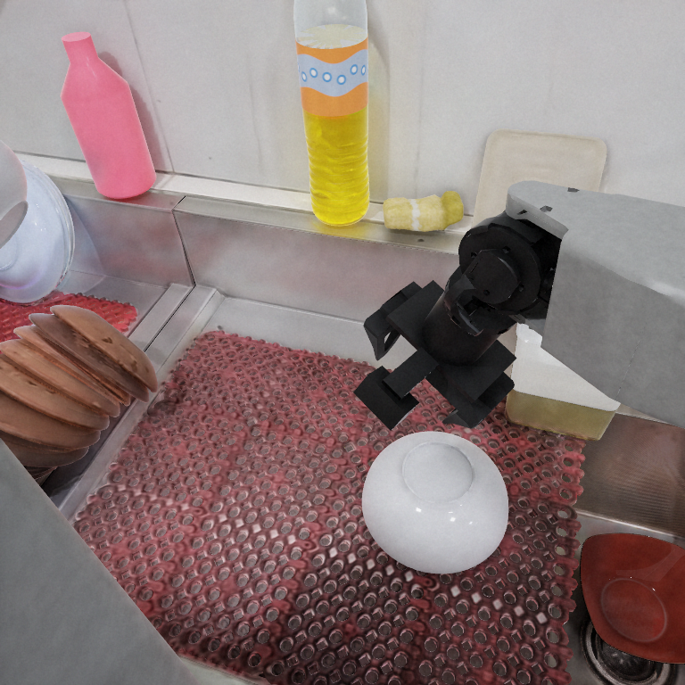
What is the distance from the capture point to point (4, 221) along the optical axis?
2.234 feet

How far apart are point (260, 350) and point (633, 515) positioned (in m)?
0.650

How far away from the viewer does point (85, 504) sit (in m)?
0.706

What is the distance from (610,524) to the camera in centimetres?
92.6

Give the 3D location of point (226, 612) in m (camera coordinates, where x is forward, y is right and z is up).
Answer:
(0.601, -0.123, -0.285)

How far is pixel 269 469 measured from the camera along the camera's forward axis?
28.63 inches

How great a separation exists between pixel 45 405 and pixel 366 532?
1.297ft

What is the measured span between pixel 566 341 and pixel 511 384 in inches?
6.73

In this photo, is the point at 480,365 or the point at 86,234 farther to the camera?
the point at 86,234

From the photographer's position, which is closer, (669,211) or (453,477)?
(669,211)

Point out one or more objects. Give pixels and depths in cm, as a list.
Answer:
- yellow sponge (404, 212): 76.0 cm
- yellow soap bottle (346, 102): 67.1 cm
- pink bottle (103, 133): 80.6 cm
- red perforated mat (524, 617): 58.4 cm

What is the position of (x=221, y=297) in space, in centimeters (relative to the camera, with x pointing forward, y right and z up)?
(96.3, -20.5, 7.6)

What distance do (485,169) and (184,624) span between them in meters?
0.642

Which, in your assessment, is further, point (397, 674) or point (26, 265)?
point (26, 265)

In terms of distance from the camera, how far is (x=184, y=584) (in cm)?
62.3

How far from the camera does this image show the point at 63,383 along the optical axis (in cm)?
66.0

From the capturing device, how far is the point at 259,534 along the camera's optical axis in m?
0.660

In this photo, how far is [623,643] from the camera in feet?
2.571
